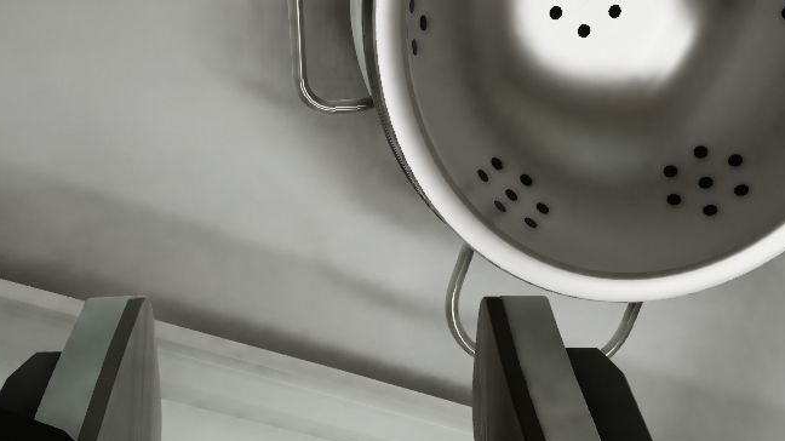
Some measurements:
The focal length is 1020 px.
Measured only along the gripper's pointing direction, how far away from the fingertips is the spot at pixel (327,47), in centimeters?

9.3 centimeters

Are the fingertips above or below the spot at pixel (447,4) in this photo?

below

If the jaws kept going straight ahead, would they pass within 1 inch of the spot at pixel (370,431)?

no

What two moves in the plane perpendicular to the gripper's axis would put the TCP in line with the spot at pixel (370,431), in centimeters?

right: 0.8 centimeters, down: 5.2 centimeters

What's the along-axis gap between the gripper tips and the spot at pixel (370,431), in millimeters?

53 millimeters

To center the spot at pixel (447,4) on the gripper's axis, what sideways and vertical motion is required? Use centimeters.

right: 2.2 centimeters, up: 2.1 centimeters

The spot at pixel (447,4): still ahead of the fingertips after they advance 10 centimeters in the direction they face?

no

